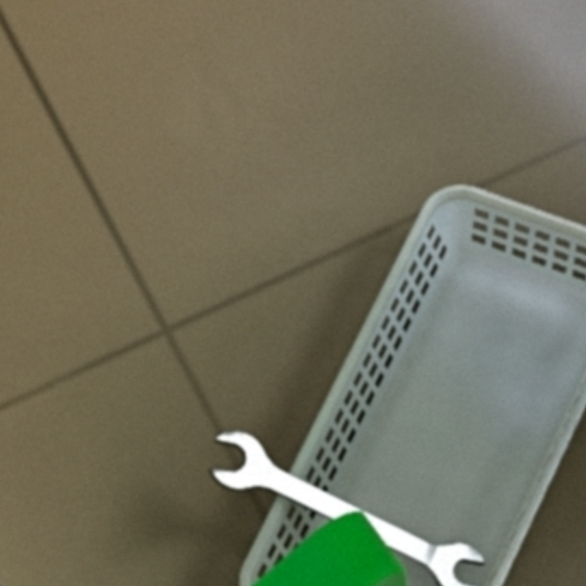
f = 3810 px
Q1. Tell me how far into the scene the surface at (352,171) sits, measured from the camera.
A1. I'd say 2.2 meters.

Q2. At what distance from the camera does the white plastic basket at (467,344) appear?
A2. The depth is 2.1 meters.

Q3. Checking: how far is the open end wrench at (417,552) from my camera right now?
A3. 2.0 meters or so.

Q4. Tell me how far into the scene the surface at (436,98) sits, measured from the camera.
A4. Estimated at 2.2 meters.

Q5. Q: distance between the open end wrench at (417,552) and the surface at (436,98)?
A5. ~0.3 meters

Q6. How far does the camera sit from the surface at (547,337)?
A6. I'd estimate 2.1 meters.

